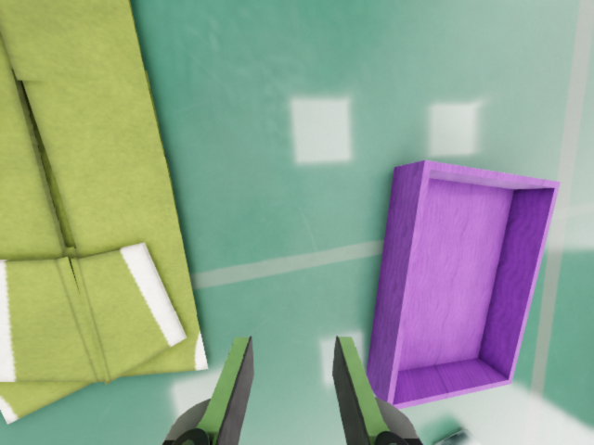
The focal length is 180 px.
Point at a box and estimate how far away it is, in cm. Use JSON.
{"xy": [436, 340], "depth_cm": 25.2}
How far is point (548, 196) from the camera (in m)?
0.218
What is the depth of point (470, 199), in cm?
23.2
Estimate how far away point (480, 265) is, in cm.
25.2
